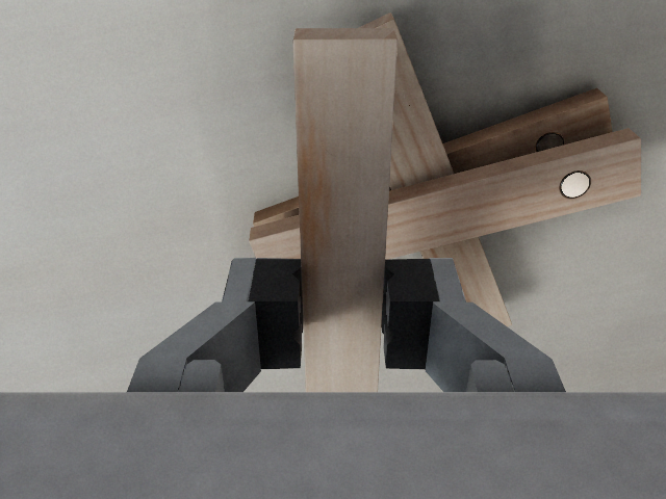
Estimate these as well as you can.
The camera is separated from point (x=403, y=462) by 2.9 inches.
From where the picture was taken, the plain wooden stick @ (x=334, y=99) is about 4.2 inches away.
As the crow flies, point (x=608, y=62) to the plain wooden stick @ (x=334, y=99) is 4.0 inches.
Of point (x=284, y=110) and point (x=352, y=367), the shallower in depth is point (x=352, y=367).
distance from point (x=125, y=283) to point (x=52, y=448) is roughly 5.2 inches
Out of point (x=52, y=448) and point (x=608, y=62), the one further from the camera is point (x=608, y=62).
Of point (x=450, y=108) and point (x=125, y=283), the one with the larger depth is point (x=125, y=283).
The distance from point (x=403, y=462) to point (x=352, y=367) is 2.7 inches.
